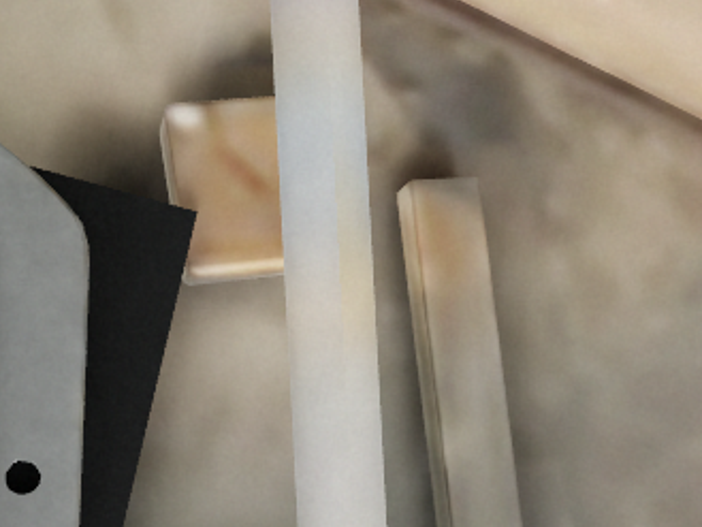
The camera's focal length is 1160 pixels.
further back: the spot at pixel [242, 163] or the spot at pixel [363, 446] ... the spot at pixel [242, 163]
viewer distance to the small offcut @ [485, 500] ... 23.0 centimetres
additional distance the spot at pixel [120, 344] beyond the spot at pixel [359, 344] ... 7.1 centimetres
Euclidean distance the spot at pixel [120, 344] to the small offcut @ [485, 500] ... 7.8 centimetres
